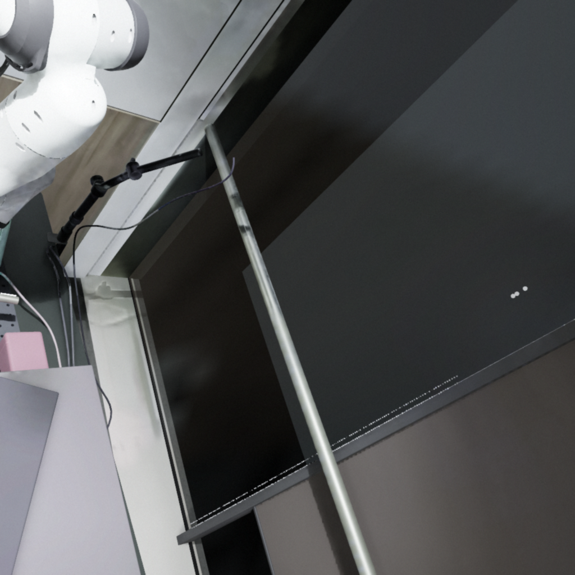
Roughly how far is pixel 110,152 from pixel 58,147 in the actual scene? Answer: 1.06 m
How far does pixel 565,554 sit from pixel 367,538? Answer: 0.49 m
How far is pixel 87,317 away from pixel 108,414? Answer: 0.41 m
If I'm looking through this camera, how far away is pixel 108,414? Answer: 2.08 m
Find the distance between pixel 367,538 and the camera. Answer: 1.40 m
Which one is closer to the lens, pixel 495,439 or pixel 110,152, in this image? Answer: pixel 495,439
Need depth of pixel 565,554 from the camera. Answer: 1.06 m
